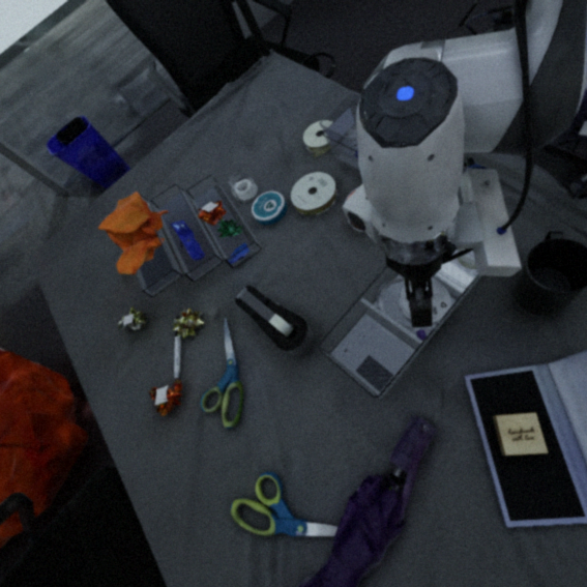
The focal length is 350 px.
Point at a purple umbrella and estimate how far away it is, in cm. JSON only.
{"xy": [363, 538], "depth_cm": 43.2}
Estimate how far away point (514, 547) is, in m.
0.435
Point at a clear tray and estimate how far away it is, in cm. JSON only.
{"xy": [200, 274], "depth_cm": 70.0}
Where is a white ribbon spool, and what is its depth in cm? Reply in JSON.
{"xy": [320, 192], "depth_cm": 73.0}
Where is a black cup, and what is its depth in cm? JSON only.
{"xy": [551, 271], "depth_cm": 52.4}
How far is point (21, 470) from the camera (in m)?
1.164
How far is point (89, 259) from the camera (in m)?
0.887
